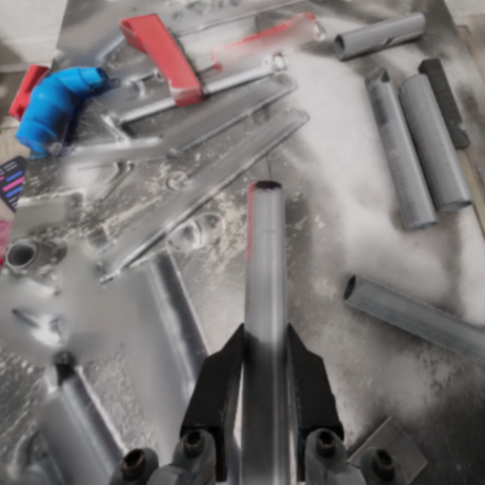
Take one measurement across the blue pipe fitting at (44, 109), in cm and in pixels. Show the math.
True span ≈ 8.3 cm
Opposite edges: (20, 143), (74, 67)
Span in pixels = √((74 - 20)² + (143 - 67)²) = 93 px
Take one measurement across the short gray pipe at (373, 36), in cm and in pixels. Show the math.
True span ≈ 9.5 cm
Opposite edges: (333, 47), (426, 22)
Span in pixels = √((426 - 333)² + (47 - 22)²) = 96 px
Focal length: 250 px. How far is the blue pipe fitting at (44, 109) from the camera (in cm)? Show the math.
Distance from the camera = focal length · true span / span in pixels = 250 · 8.3 / 93 = 22.3 cm
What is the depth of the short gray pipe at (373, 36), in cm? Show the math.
Distance from the camera = focal length · true span / span in pixels = 250 · 9.5 / 96 = 24.7 cm
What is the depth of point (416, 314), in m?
0.16
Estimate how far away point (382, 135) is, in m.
0.22
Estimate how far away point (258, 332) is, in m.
0.11
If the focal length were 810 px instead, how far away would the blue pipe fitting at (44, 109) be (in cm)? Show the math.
Distance from the camera = focal length · true span / span in pixels = 810 · 8.3 / 93 = 72.3 cm
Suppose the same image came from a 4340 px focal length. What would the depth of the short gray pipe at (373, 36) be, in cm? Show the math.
Distance from the camera = focal length · true span / span in pixels = 4340 · 9.5 / 96 = 429.5 cm
